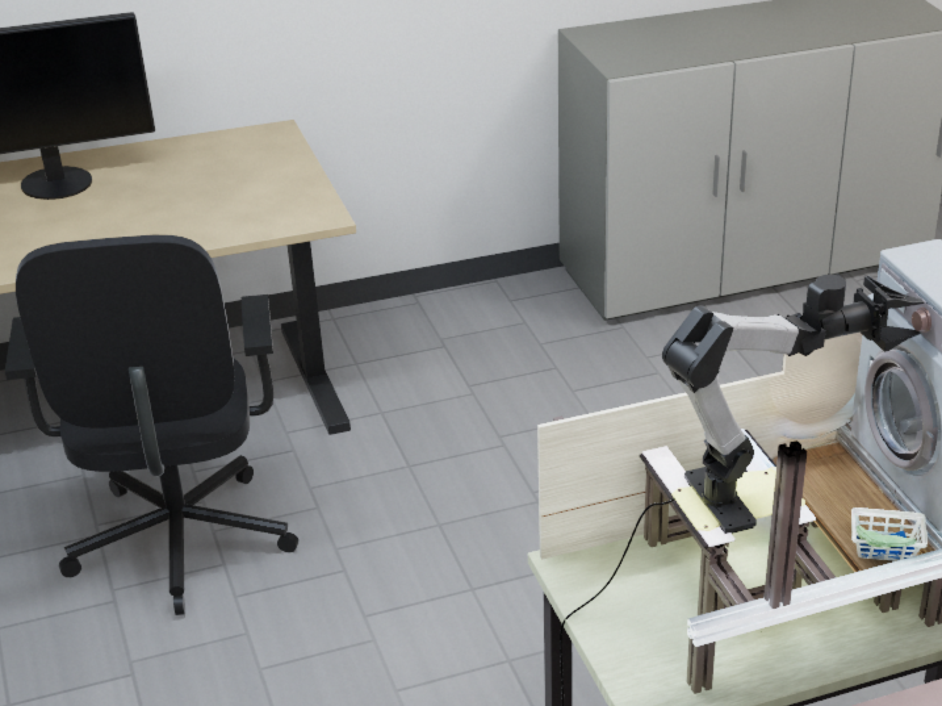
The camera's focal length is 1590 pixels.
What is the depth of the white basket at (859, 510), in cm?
309.5
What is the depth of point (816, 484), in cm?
334.8
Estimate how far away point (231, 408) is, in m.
4.20
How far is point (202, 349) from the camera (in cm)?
386.0
